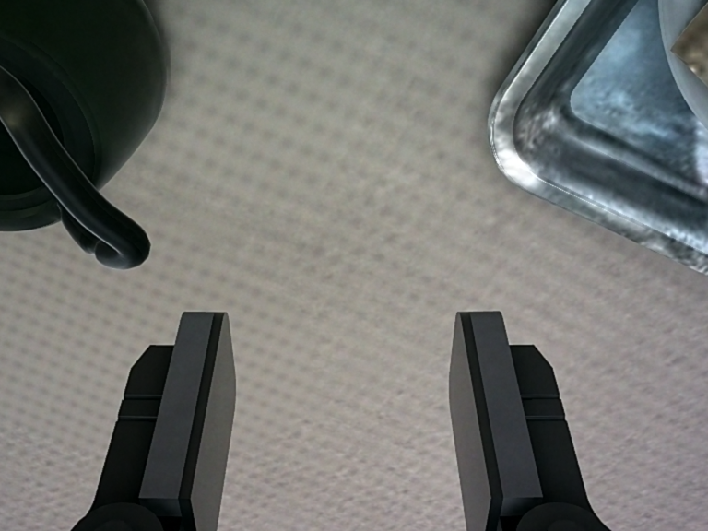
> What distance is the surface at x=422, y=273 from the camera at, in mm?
The camera sees the surface at x=422, y=273 at a depth of 379 mm.
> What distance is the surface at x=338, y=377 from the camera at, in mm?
The camera sees the surface at x=338, y=377 at a depth of 425 mm.
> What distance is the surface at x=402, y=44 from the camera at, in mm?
The camera sees the surface at x=402, y=44 at a depth of 309 mm.
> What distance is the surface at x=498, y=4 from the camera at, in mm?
The camera sees the surface at x=498, y=4 at a depth of 298 mm.
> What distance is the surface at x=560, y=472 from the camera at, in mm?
The camera sees the surface at x=560, y=472 at a depth of 119 mm.
